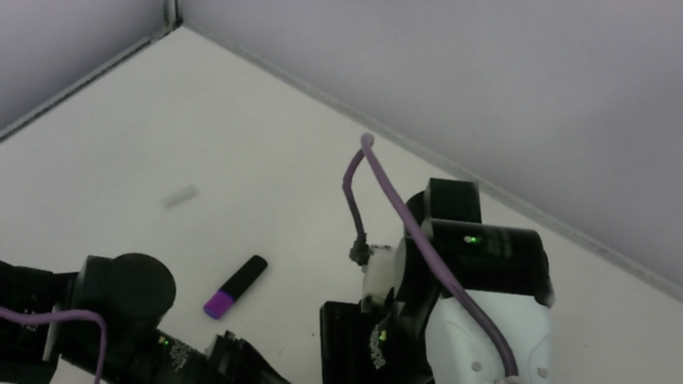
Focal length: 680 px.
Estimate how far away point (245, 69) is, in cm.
116.7
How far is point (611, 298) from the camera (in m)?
0.952
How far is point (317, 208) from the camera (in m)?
0.991
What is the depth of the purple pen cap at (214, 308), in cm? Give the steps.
Actual size: about 3.3 cm
Endpoints: (208, 315), (227, 296)
Size in pixels = sqrt((227 - 208)^2 + (315 - 296)^2) = 27 px
Distance from the camera = focal length * actual size / size in pixels = 680 * 3.3 / 27 = 83.1 cm
